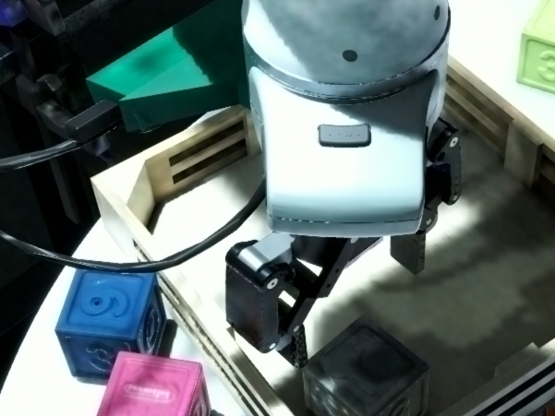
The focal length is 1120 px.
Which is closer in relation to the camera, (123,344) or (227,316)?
(227,316)

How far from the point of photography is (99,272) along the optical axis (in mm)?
728

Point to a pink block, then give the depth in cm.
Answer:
[147, 402], 66.3 cm

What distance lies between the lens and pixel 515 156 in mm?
803

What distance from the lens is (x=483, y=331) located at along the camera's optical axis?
0.73 meters

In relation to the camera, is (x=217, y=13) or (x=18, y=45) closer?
(x=217, y=13)

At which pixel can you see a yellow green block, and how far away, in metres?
[551,31], 0.850 metres

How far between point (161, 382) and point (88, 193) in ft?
1.46

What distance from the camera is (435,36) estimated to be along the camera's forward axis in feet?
1.47

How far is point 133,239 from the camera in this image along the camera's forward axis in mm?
758

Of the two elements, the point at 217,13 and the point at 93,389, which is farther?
the point at 93,389

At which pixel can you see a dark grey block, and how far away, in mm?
(359, 397), 649 mm

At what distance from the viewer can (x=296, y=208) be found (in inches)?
17.18

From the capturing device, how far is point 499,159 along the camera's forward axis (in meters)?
0.83

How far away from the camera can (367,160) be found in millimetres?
437

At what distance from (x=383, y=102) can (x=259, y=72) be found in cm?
5.3

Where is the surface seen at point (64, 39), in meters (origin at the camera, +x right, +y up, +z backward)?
(-0.184, 0.146, -0.962)

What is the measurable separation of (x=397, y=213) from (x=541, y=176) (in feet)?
1.31

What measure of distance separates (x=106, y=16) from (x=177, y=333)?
0.35 meters

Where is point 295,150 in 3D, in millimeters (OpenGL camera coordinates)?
(7, 23, -442)
